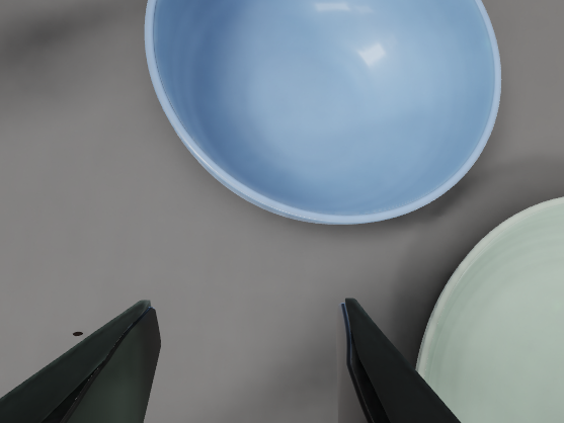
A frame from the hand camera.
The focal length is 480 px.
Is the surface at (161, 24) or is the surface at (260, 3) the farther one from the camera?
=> the surface at (260, 3)
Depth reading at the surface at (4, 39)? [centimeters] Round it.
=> approx. 21 centimeters
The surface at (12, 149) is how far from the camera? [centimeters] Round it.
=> approx. 20 centimeters
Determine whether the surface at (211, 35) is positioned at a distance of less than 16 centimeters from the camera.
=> no
